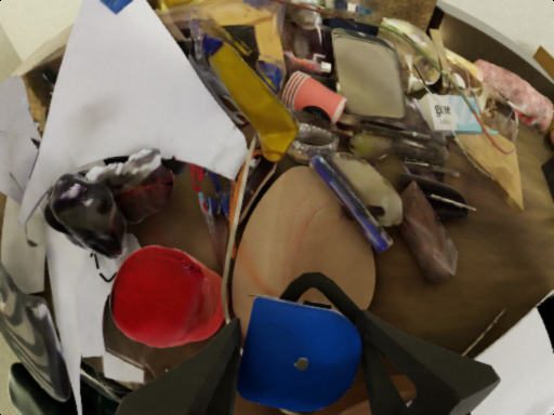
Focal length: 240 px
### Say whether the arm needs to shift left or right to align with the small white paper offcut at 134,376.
Relative to the end effector, the small white paper offcut at 134,376 falls on the left.

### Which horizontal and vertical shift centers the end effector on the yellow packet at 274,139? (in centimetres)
The planar move that aligns the end effector with the yellow packet at 274,139 is 1.4 cm to the left and 8.7 cm up.

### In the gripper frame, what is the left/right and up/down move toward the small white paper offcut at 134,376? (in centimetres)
The alignment correction needed for the small white paper offcut at 134,376 in the tool frame is 16.2 cm to the left and 13.2 cm down.

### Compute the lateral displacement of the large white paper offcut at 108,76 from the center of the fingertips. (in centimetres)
The lateral shift required before the jaws line up with the large white paper offcut at 108,76 is 19.8 cm to the left.

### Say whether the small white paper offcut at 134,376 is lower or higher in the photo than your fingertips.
The small white paper offcut at 134,376 is lower in the photo.

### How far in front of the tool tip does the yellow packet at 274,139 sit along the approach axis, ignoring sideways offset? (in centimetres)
Only counting the approach direction, the yellow packet at 274,139 is forward of the fingertip plane by 14.1 cm.

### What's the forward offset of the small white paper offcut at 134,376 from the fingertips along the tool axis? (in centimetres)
Along the gripper's pointing direction, the small white paper offcut at 134,376 lies ahead of the fingertips by 2.5 cm.

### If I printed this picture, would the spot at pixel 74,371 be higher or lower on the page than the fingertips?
The spot at pixel 74,371 is lower in the picture.

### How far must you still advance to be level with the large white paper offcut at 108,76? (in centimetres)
The gripper's remaining advance to be level with the large white paper offcut at 108,76 is 13.4 cm.

